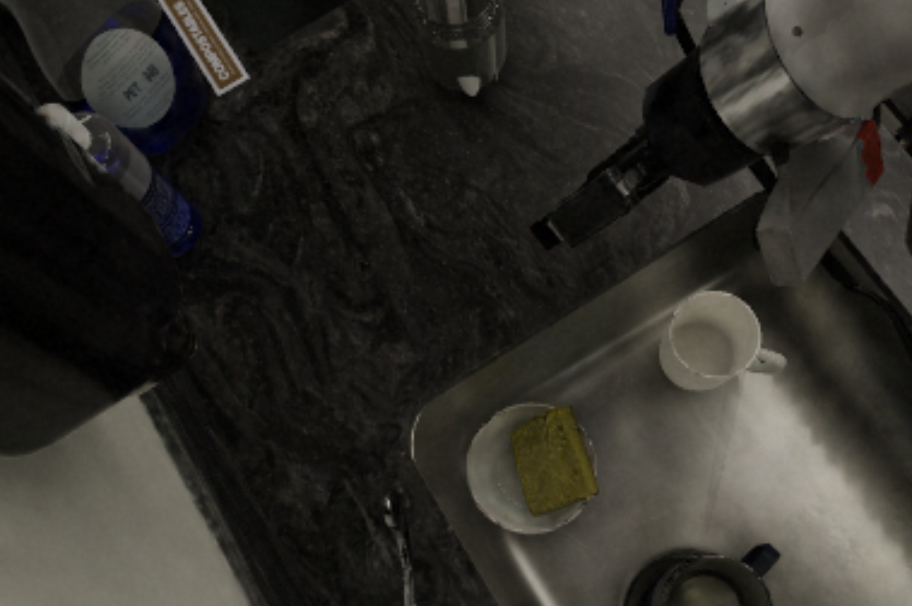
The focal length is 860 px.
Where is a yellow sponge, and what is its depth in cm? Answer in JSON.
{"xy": [549, 484], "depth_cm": 77.4}
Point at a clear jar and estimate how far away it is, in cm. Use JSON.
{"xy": [441, 44], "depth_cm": 69.9}
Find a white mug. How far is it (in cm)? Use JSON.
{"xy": [699, 357], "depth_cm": 83.2}
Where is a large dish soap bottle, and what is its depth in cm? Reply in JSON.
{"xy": [99, 22], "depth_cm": 62.4}
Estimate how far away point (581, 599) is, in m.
0.790
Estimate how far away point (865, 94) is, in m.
0.434
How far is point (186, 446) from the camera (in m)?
0.604
